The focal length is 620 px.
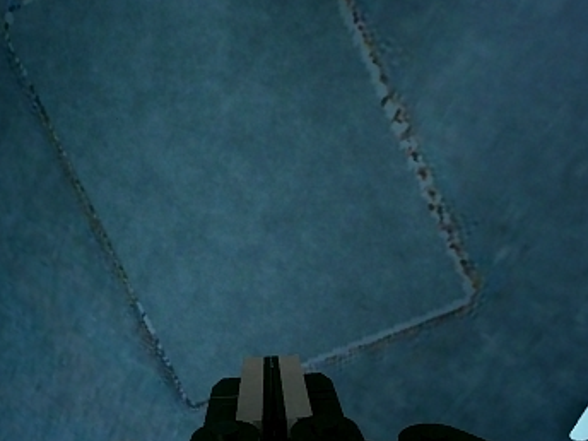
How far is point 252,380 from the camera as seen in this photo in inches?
5.32

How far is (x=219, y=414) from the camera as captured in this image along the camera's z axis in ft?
0.420

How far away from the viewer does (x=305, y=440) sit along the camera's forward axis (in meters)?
0.106

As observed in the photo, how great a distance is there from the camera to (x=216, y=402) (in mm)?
134

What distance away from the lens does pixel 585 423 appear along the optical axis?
25.4 cm

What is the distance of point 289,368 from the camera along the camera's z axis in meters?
0.141

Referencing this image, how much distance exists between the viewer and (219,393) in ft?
0.453

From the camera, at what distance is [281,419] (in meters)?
0.116

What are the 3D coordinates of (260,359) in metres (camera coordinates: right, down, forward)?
(-0.008, 0.033, 0.147)

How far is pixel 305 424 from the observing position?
112mm

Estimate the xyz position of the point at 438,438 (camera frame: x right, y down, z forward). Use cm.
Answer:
(2.4, 3.6, 10.2)
